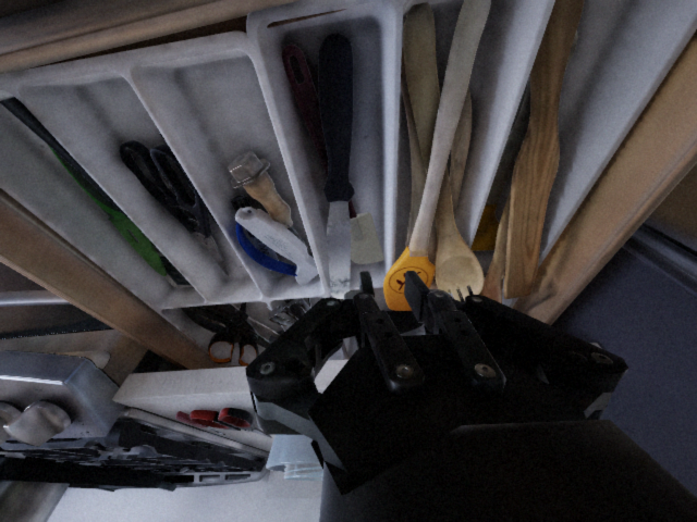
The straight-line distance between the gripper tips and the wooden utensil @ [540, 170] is 0.197m.
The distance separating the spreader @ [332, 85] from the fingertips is 0.166m.
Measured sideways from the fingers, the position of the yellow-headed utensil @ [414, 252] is 0.049m to the right.
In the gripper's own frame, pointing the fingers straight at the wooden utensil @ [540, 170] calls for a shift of 0.160m to the right and 0.085m up.
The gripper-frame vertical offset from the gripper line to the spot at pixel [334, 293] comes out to 0.078m down.
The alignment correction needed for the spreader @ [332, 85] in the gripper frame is 0.041m to the left and 0.148m up.
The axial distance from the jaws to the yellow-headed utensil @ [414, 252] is 0.089m.
